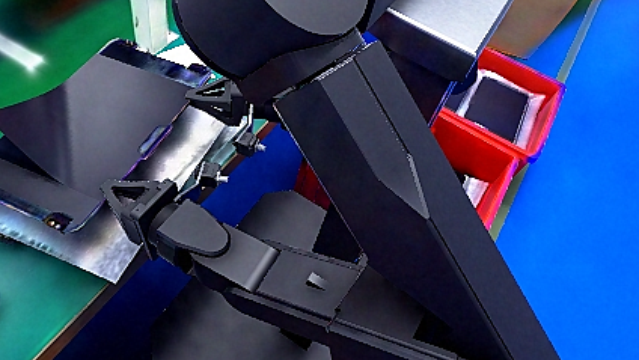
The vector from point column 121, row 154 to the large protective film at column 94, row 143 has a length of 45 mm.
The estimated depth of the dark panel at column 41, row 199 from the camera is 615 mm.
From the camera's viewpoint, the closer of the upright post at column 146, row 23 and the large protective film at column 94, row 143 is the large protective film.
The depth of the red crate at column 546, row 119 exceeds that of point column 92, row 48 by 882 mm.
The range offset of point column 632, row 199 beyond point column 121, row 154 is 1409 mm.
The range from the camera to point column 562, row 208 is 1981 mm.
